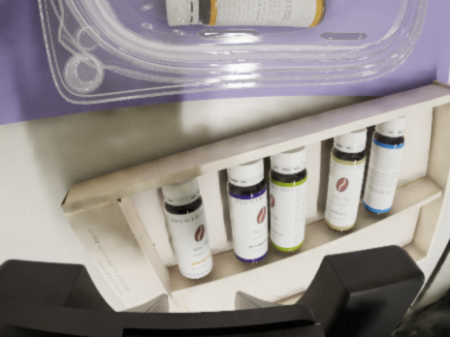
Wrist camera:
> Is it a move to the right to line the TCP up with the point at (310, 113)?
yes
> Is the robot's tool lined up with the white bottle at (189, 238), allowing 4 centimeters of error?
yes
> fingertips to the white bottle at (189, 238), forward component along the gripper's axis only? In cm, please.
3.4 centimeters
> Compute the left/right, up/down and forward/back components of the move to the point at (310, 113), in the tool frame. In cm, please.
7.1 centimeters to the right; 8.5 centimeters up; 6.8 centimeters forward
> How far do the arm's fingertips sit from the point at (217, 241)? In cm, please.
6.4 centimeters
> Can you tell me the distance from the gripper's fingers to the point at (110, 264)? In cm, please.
6.4 centimeters
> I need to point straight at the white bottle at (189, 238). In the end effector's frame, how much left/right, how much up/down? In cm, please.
0.6 centimeters to the left; 1.6 centimeters up
